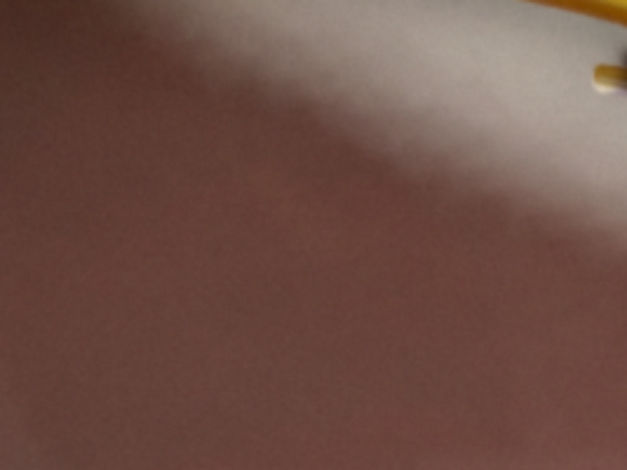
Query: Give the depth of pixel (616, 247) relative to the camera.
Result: 17.5cm
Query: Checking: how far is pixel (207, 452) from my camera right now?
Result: 18.7cm
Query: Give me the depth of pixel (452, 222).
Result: 17.4cm
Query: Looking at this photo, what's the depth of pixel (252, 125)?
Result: 17.0cm
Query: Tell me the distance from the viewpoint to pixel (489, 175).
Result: 17.2cm
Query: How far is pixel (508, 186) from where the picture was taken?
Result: 17.2cm
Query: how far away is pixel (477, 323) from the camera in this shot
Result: 17.9cm
